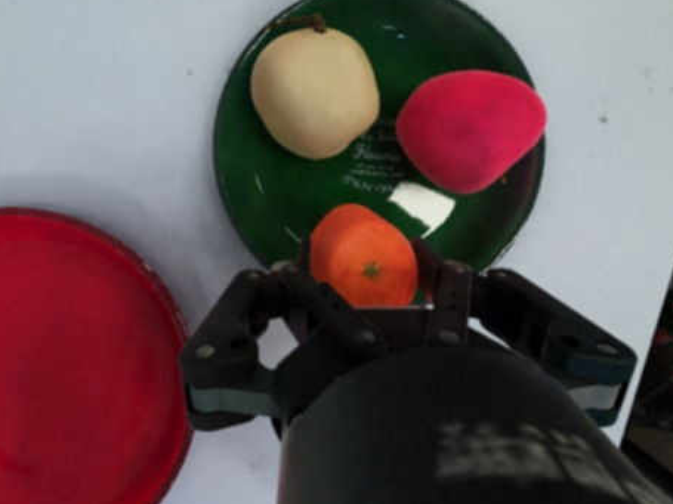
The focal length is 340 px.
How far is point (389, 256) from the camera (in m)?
0.168
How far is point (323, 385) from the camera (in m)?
0.096
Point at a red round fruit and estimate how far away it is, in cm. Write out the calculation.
Pixel: (477, 110)
Edges: (420, 85), (515, 162)
Size in pixels = √((515 - 420)² + (162 - 85)²) = 122 px
Real size ≈ 7.1 cm
Distance = focal length × real size / size in pixels = 340 × 7.1 / 122 = 19.8 cm
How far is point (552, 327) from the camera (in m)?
0.116
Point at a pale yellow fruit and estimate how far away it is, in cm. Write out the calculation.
Pixel: (308, 74)
Edges: (290, 18), (336, 155)
Size in pixels = √((336 - 290)² + (155 - 18)²) = 145 px
Real size ≈ 8.8 cm
Distance = focal length × real size / size in pixels = 340 × 8.8 / 145 = 20.6 cm
